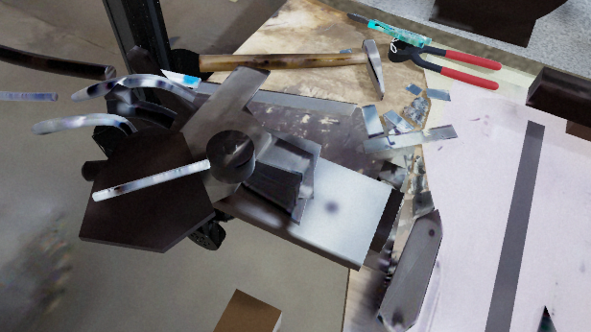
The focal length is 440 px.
- In this image, which is closer: the flat grey strip at pixel (x=518, y=231) or point (x=421, y=35)?
- the flat grey strip at pixel (x=518, y=231)
- From this vantage point, how far off is the dark curved rod at pixel (x=33, y=58)?
- ~0.608 m
- Next: the dark grey metal strips at pixel (x=546, y=324) or the teal handled pliers at pixel (x=396, y=34), which is closer to the camera?
- the dark grey metal strips
- whether the long black block at pixel (x=585, y=116) is farther from the viewer than the metal machine at pixel (x=185, y=146)
(yes/no)
- yes
- How far from the long black block at pixel (x=585, y=116) is the dark grey metal strips at pixel (x=546, y=324)?
- ~0.349 m
